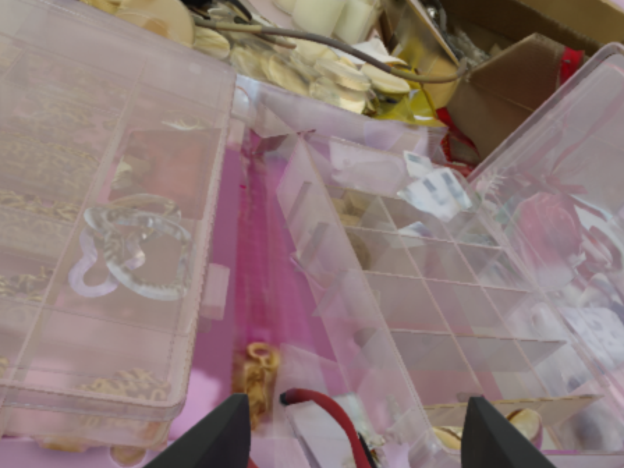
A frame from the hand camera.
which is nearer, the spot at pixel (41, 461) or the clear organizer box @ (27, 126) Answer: The spot at pixel (41, 461)
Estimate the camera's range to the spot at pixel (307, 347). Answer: Roughly 0.315 meters
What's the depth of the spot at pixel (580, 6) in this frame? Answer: Roughly 0.647 meters
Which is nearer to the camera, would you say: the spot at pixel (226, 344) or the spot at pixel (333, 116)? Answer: The spot at pixel (226, 344)
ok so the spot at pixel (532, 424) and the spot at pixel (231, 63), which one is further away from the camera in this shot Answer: The spot at pixel (231, 63)
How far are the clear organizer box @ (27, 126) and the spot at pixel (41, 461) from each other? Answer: Roughly 0.166 meters
